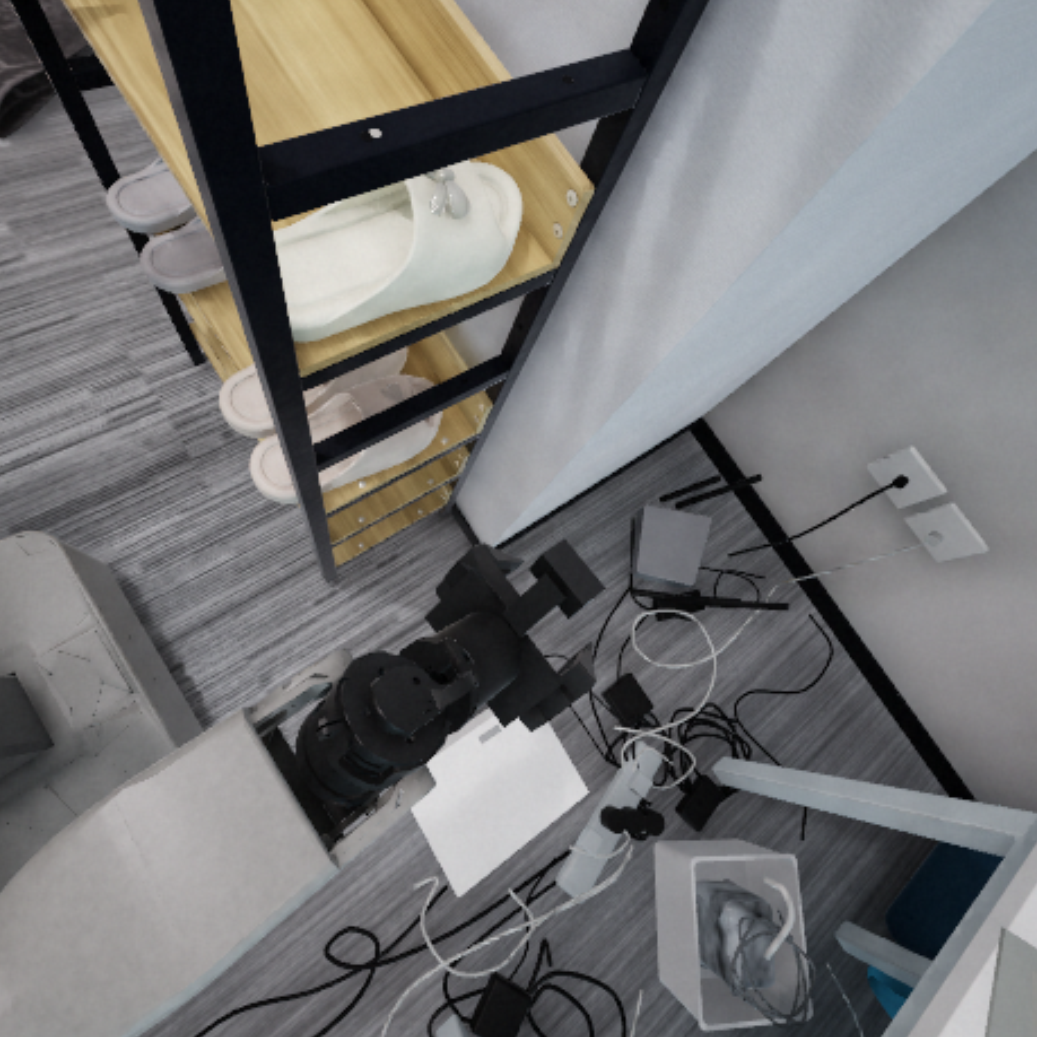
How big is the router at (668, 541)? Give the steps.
Physical size ~ 18.1 cm
Opposite edges: (660, 582), (675, 510)
Size in pixels = sqrt((675 - 660)**2 + (582 - 510)**2) = 74 px
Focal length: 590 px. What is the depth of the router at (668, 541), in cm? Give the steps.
Depth = focal length * physical size / size in pixels = 590 * 18.1 / 74 = 144.3 cm
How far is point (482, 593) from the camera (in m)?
0.422
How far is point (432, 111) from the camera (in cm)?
31.6
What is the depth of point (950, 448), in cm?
103.6
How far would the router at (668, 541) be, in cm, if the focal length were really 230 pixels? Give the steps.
Depth = focal length * physical size / size in pixels = 230 * 18.1 / 74 = 56.3 cm
